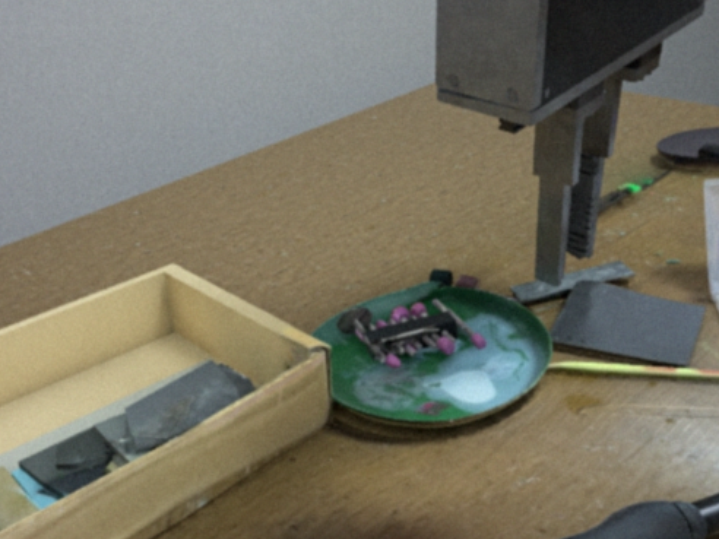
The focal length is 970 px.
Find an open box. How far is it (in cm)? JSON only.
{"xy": [31, 362], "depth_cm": 49.4}
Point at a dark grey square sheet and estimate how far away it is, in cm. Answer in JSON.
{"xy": [633, 333], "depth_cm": 50.3}
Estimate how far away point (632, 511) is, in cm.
35.6
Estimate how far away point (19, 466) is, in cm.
42.8
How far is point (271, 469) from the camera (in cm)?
43.1
